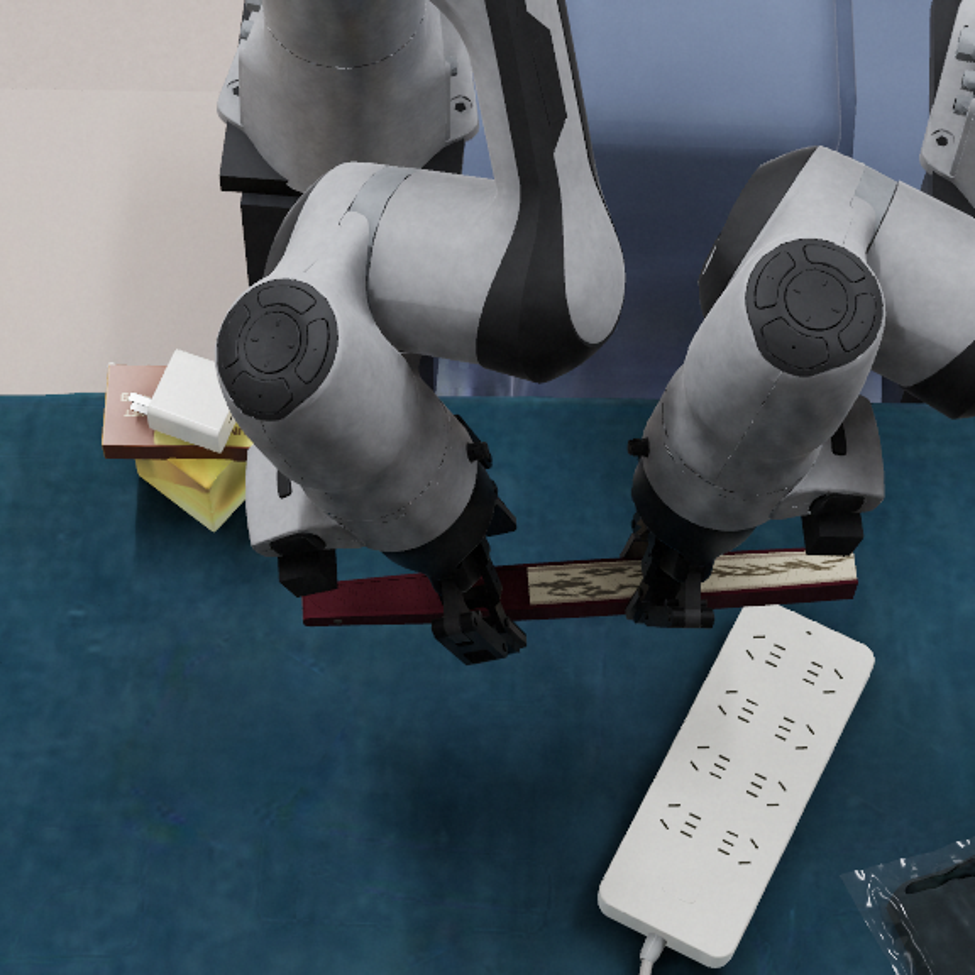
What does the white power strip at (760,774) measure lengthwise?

25cm

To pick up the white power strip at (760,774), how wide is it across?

9cm

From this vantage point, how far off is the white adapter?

175cm

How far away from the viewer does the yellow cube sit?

180cm

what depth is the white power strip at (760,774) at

173cm

